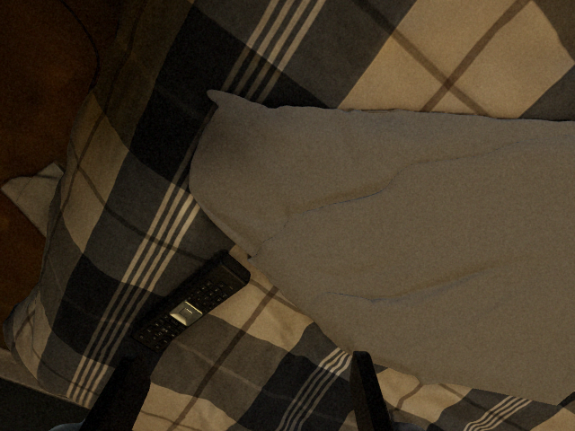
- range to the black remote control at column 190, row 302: 15 in
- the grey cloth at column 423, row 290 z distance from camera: 15 in
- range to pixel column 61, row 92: 34 in
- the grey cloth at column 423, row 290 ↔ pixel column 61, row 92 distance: 42 in
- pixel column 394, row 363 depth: 18 in
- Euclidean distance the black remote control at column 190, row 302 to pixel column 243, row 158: 8 in
